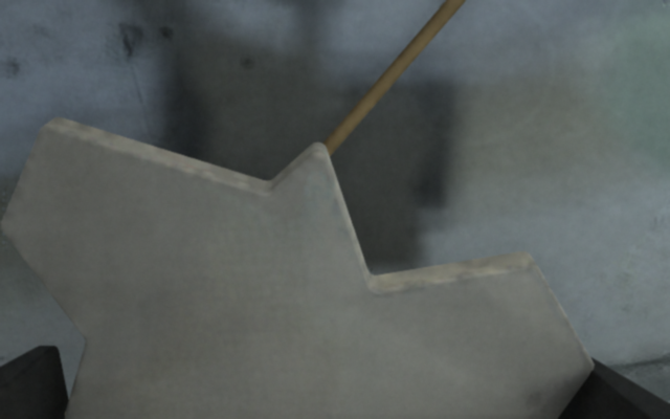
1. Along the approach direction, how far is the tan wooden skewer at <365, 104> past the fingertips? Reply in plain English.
Estimated 6.3 centimeters.
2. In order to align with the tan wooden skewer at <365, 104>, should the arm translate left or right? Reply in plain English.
For the tan wooden skewer at <365, 104>, it's right.
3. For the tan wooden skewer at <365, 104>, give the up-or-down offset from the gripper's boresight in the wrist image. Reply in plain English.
About 2.6 centimeters up.
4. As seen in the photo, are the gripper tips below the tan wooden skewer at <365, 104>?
Yes.
